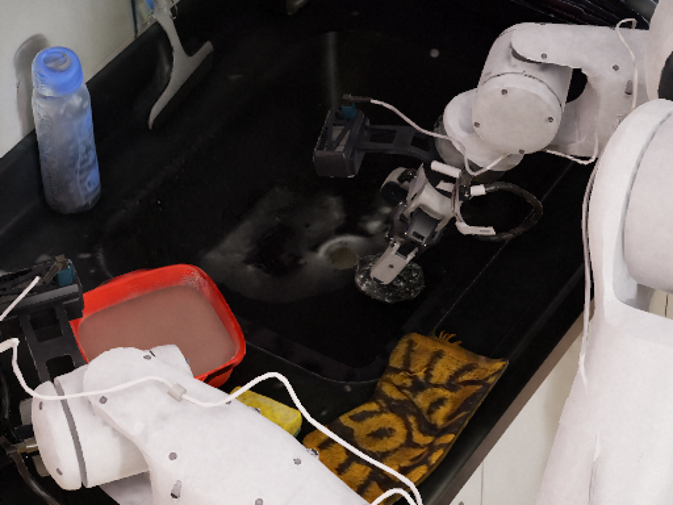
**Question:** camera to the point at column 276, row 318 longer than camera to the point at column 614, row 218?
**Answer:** yes

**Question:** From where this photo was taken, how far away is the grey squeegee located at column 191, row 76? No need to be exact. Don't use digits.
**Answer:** seven feet

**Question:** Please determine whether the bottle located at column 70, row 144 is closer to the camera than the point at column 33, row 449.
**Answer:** no

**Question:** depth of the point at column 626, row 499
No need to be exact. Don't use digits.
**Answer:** four feet

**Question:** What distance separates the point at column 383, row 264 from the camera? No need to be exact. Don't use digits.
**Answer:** six feet

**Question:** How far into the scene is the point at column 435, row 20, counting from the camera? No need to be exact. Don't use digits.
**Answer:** seven feet

